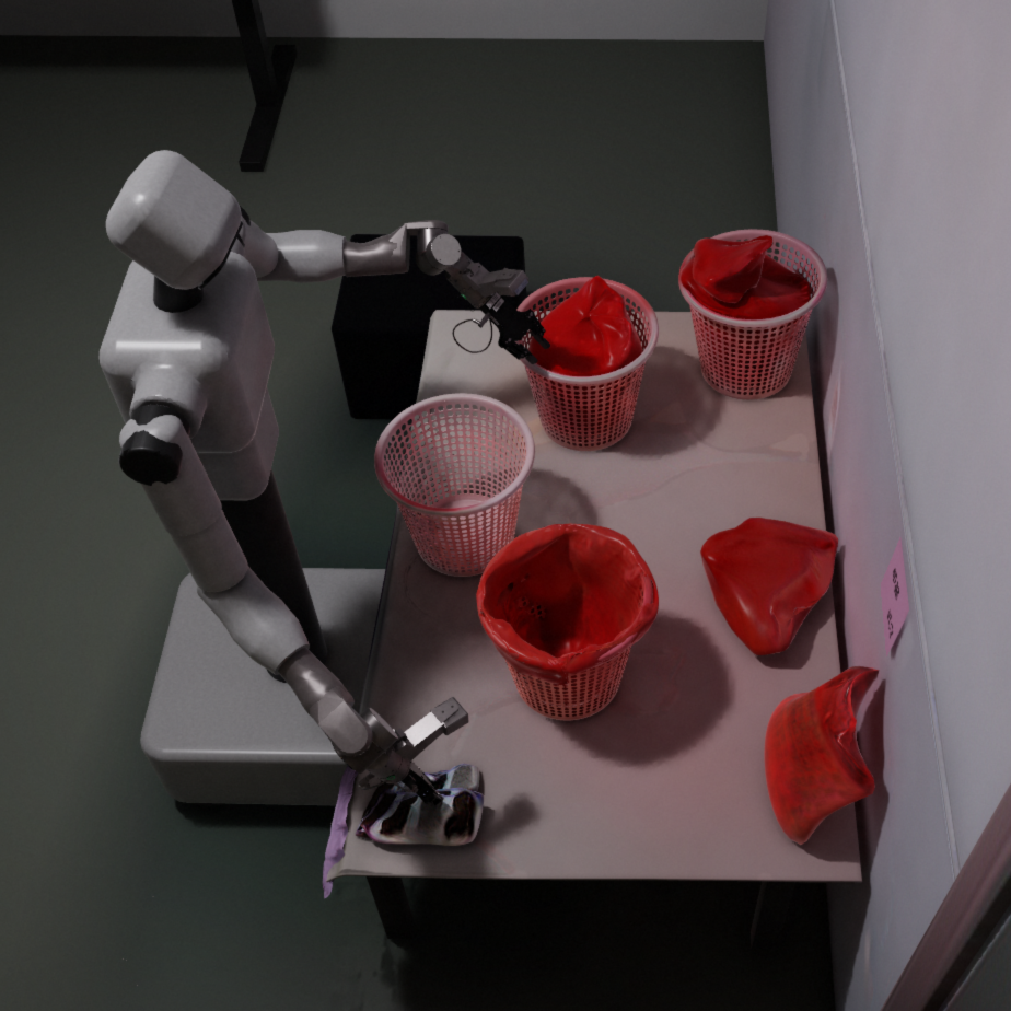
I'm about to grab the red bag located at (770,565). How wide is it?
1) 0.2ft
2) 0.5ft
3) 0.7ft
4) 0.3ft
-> 3)
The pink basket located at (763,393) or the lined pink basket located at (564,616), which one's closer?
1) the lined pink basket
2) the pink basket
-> 1)
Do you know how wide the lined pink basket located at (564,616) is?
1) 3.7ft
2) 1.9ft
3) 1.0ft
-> 3)
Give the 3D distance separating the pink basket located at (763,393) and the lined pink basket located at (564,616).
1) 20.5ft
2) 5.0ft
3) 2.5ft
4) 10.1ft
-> 3)
